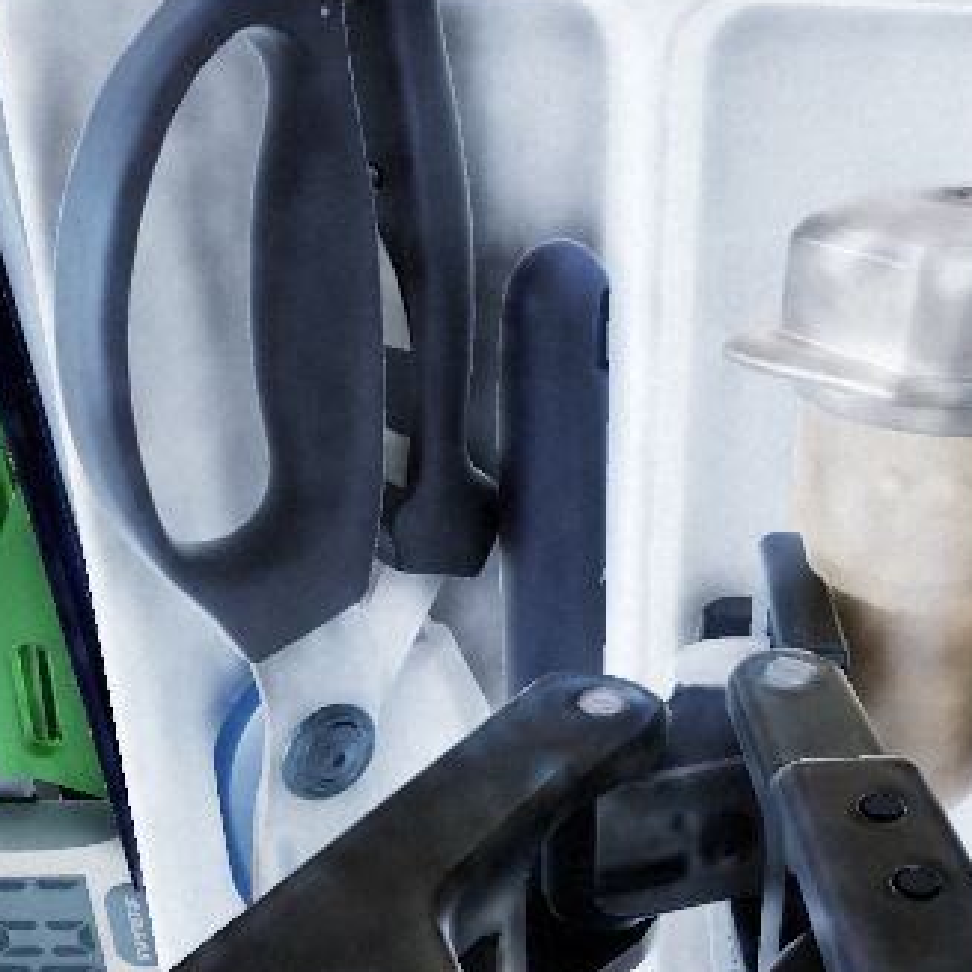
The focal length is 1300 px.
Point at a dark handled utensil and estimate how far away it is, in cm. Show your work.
Position in the image: (572, 536)
Edges: (499, 469), (608, 470)
Apparent span = sqrt((608 - 499)^2 + (470 - 469)^2) = 109 px
True span ≈ 2.0 cm
Depth = focal length * true span / apparent span = 1300 * 2.0 / 109 = 23.9 cm
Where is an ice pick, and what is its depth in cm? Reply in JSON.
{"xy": [908, 456], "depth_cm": 13.7}
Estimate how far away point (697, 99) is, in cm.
21.2
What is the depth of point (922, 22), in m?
0.22
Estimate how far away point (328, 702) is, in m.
0.24
